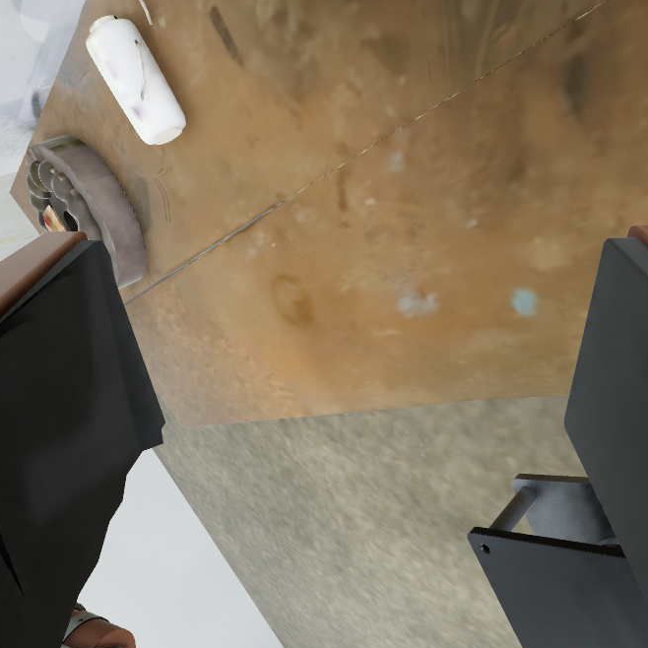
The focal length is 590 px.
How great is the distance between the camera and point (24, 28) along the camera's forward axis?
0.59 meters

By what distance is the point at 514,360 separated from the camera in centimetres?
30.8

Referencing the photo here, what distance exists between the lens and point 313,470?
161.0 cm

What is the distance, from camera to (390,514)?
142.9 cm

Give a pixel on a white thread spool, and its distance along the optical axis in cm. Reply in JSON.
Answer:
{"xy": [149, 111], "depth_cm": 39.4}

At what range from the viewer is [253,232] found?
1.396 ft

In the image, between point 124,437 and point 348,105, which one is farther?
point 348,105

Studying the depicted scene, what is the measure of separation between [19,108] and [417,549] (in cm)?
121.3

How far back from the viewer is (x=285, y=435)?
1.63m

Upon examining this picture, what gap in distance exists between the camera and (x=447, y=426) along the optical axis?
1.11m

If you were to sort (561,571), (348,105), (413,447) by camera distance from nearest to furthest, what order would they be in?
(348,105)
(561,571)
(413,447)

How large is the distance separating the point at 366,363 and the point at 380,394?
0.081 feet

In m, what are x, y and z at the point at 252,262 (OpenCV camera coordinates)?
(-0.052, -0.044, 0.444)

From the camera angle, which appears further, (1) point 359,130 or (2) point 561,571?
(2) point 561,571

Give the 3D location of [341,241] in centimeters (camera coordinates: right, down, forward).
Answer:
(1.1, -4.9, 36.3)

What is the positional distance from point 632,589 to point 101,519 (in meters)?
0.51

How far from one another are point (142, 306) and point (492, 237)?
44.5cm

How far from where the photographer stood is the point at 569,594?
1.647 ft
